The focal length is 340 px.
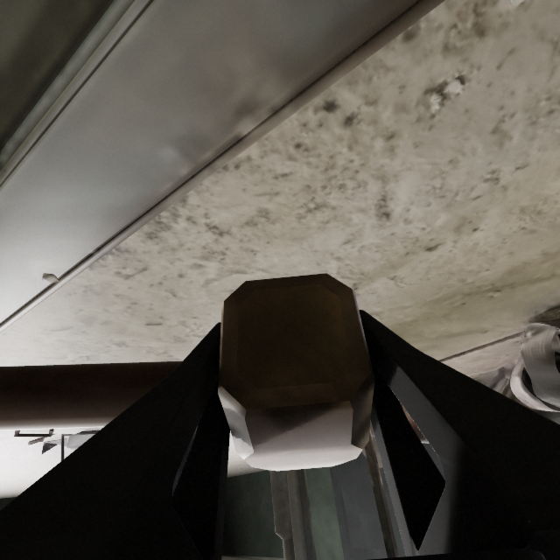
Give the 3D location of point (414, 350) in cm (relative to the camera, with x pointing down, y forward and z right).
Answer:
(1.7, 8.2, 3.2)

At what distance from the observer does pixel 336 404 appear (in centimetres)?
7.7

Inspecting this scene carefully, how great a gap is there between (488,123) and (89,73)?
0.39m

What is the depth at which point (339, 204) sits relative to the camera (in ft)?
1.44

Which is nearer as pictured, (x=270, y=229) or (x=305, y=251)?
(x=270, y=229)

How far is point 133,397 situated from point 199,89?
109mm

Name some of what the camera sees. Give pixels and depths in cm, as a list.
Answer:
- grey coiled metal strap (547, 389): 109.5 cm

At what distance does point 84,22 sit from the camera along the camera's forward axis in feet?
0.47

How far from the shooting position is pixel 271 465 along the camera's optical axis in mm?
122

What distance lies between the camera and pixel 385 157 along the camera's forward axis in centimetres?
38.4

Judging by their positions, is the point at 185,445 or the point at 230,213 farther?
the point at 230,213

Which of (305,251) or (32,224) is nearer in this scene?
(32,224)

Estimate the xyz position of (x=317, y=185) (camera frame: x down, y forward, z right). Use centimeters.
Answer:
(-11.2, 40.8, 4.4)

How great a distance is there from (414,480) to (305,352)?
4.5cm

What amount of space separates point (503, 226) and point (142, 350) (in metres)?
0.74

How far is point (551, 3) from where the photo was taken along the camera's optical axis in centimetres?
27.0

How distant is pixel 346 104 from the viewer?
0.32 metres

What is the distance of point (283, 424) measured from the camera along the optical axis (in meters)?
0.08
